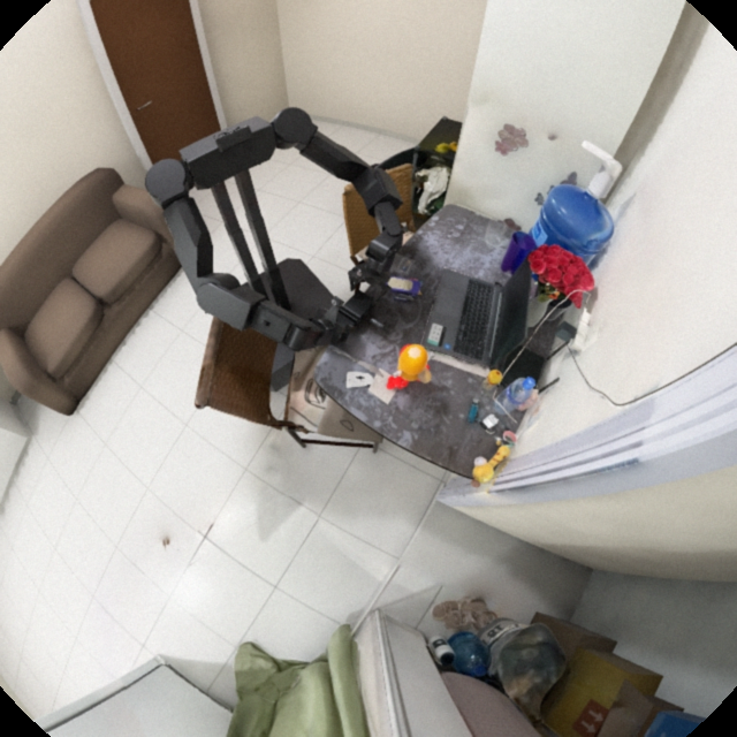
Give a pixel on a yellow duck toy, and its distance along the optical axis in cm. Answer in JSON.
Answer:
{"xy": [411, 362], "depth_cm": 86.2}

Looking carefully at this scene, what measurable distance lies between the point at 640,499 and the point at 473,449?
1.853 feet

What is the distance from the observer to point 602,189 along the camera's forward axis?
2.582 feet

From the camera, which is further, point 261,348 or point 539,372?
point 261,348

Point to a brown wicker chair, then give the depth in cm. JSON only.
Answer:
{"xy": [238, 380], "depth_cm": 109.2}

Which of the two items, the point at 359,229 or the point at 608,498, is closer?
the point at 608,498

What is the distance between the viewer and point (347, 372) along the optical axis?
104.7 cm

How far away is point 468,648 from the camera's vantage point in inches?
41.52

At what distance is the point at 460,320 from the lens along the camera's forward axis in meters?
1.12

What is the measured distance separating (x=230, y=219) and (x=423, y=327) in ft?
2.61

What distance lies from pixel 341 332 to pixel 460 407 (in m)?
0.43

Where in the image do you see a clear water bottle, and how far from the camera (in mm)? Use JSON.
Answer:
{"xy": [514, 396], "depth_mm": 866}

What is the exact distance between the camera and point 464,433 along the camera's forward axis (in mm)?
976

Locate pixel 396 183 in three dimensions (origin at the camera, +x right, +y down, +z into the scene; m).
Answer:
(0.134, -0.877, 1.423)

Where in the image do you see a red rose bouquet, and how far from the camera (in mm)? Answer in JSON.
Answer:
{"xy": [570, 271], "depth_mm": 815}

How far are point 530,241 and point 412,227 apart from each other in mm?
706

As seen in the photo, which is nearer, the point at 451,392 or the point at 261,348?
the point at 451,392

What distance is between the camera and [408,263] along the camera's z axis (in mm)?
1211

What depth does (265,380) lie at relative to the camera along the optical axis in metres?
1.22

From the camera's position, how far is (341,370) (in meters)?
1.05

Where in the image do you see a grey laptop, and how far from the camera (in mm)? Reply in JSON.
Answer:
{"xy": [465, 324], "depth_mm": 1111}

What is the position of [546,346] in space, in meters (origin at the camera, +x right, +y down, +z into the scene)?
(0.649, -0.082, 1.104)
